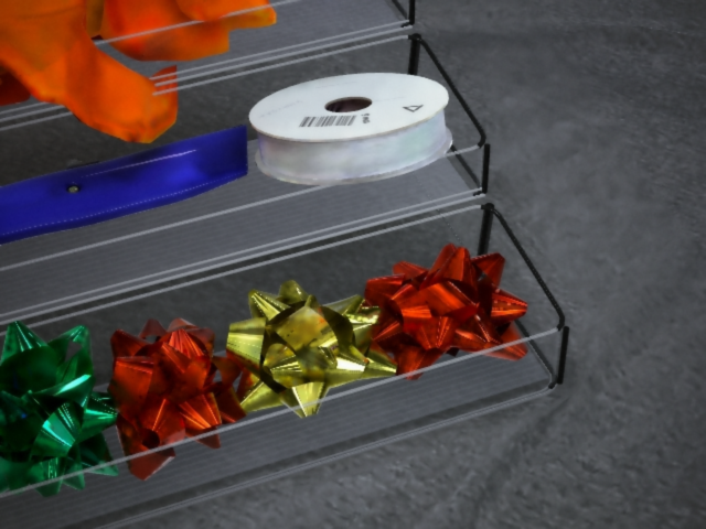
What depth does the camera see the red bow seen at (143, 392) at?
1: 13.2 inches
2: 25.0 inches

2: 25.0 inches

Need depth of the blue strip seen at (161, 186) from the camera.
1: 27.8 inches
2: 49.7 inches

1: 27.8 inches

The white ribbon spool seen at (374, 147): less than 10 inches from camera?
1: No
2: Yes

1: No

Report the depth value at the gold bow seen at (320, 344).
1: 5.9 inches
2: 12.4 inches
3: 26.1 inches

3: 26.1 inches

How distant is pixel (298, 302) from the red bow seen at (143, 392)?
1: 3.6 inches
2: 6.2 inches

1: 3.6 inches

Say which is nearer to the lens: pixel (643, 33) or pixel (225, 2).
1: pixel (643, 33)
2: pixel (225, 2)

2: pixel (225, 2)

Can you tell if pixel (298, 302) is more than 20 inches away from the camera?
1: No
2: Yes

2: Yes

